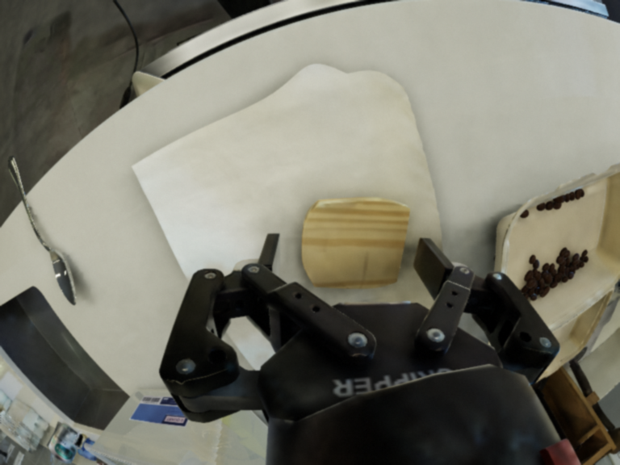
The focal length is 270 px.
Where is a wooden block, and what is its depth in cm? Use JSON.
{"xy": [351, 244], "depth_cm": 16.9}
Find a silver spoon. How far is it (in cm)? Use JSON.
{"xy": [66, 281], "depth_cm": 18.5}
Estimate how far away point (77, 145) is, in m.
0.144
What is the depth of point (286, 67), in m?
0.134
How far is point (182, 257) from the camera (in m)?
0.170
